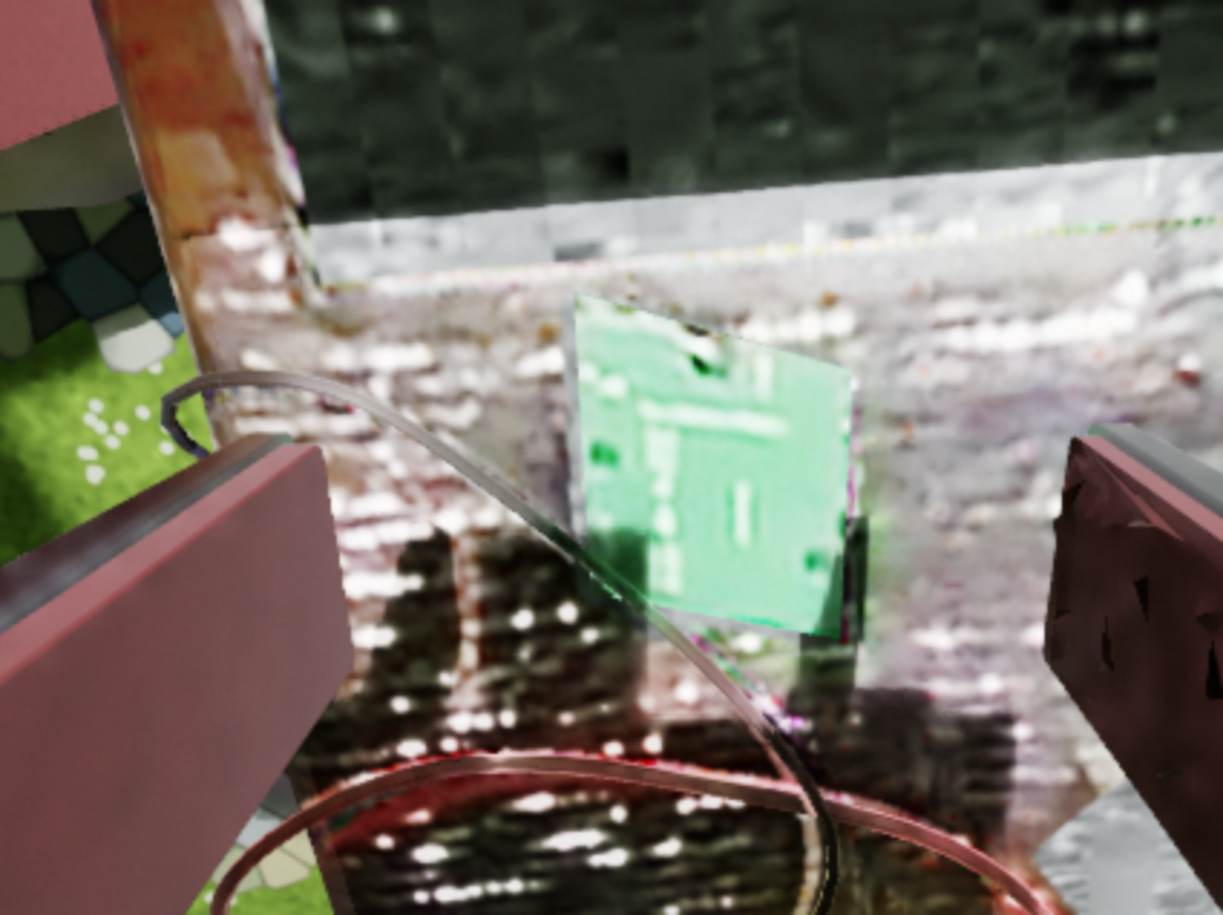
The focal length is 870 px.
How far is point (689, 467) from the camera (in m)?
0.14
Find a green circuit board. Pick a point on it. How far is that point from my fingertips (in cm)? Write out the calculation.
Where the fingertips would meet: at (693, 553), depth ≈ 7.6 cm
Green circuit board: at (712, 438), depth ≈ 13.4 cm
Forward = object depth − fingertip depth = 13.4 − 7.6 = 5.8 cm
Right of the fingertips ≈ 0.2 cm
Down from the fingertips ≈ -1.1 cm
Straight-line distance = √(forward² + right² + down²) = √(5.8² + 0.2² + (-1.1)²) = 5.9 cm
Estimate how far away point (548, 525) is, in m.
0.14
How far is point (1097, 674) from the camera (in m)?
0.07
